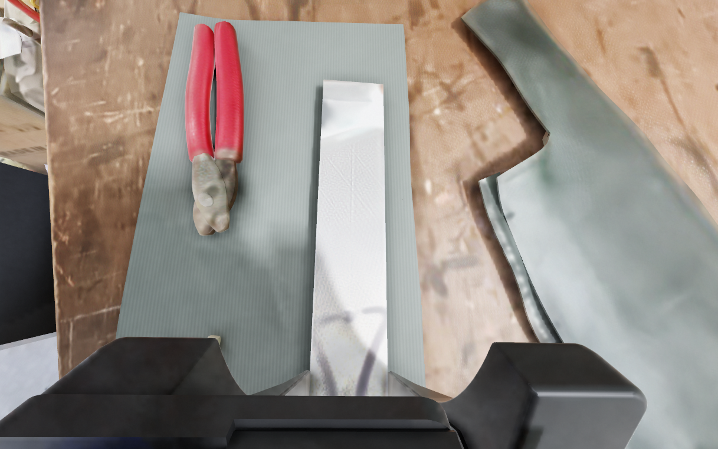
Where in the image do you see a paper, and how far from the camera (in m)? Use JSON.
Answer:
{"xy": [11, 45], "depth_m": 0.676}

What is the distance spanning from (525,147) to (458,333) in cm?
14.8

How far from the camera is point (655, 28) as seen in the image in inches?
7.87

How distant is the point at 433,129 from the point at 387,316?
143mm

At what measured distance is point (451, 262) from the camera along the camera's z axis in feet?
0.542

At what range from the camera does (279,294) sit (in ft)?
0.505

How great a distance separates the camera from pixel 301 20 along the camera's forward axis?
194 mm

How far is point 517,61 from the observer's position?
7.04 inches

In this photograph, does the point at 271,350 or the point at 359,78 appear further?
the point at 359,78

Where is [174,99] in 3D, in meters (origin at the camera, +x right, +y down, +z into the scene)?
(-0.140, -0.095, 0.175)

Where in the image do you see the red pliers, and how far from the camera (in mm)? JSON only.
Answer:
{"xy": [207, 183], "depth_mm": 152}

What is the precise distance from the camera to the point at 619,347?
149 millimetres

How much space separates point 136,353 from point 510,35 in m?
0.276

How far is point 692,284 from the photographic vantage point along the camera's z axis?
15.7 centimetres

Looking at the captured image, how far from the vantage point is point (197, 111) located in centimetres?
16.0

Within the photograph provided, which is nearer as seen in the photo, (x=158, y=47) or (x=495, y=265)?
(x=495, y=265)

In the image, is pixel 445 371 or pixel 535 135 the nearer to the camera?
pixel 445 371

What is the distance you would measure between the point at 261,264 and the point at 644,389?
25.2cm

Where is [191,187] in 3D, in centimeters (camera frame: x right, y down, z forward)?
(-11.7, -2.6, 16.3)
